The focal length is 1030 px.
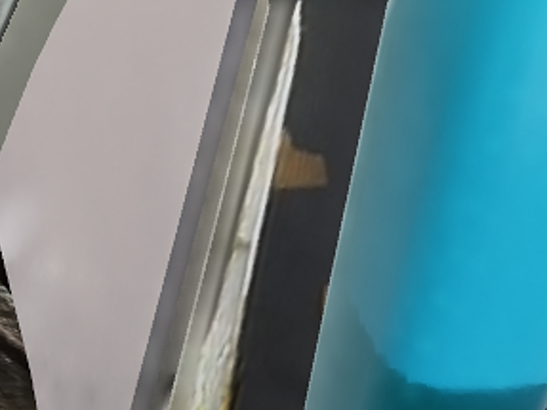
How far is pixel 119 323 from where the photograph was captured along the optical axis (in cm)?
29.0

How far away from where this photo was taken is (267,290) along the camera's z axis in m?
0.376

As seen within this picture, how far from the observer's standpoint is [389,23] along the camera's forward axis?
0.243ft

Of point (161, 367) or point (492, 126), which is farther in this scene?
point (161, 367)

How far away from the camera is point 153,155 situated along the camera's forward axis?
308 mm

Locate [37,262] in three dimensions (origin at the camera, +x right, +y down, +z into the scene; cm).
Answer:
(-5.6, 1.3, 24.1)

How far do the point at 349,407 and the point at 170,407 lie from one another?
0.897 ft

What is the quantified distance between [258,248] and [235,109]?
0.062m

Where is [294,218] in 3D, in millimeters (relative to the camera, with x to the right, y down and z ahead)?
(8, 5, 390)

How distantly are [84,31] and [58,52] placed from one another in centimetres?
1.5

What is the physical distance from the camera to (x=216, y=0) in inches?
14.12

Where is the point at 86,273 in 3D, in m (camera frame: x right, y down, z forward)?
(-0.049, 0.018, 0.267)

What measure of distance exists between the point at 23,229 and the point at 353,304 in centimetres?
16.0

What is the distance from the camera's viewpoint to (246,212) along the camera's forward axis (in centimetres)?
39.4

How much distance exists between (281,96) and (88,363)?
179 millimetres

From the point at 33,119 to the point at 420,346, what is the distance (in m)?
0.175

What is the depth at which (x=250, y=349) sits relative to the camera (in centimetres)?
36.4

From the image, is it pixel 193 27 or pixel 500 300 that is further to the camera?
pixel 193 27

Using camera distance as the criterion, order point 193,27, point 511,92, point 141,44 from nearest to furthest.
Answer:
1. point 511,92
2. point 141,44
3. point 193,27

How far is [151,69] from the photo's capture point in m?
0.301

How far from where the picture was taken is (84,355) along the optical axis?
0.270 m

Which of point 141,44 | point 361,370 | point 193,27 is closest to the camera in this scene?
point 361,370
